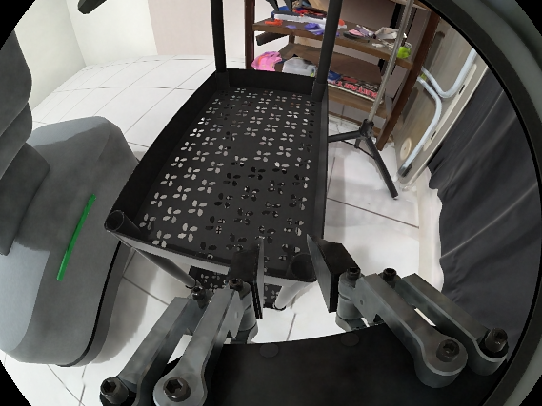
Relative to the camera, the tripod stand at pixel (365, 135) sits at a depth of 583 mm.
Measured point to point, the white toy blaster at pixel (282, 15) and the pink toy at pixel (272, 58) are 200 mm apart.
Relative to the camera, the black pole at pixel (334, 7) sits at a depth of 197 mm.
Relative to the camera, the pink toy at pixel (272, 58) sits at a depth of 587 mm.
